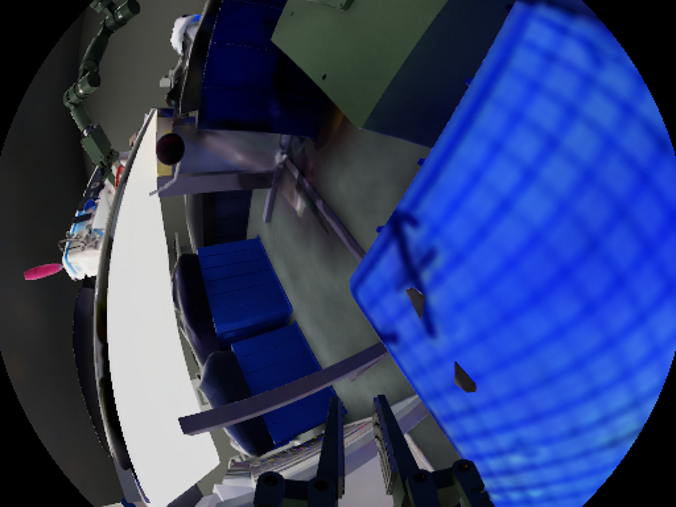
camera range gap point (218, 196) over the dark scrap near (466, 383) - 139 centimetres.
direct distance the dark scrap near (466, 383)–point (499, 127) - 21 centimetres.
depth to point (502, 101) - 12 centimetres.
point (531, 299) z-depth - 13 centimetres.
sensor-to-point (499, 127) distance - 13 centimetres.
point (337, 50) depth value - 29 centimetres.
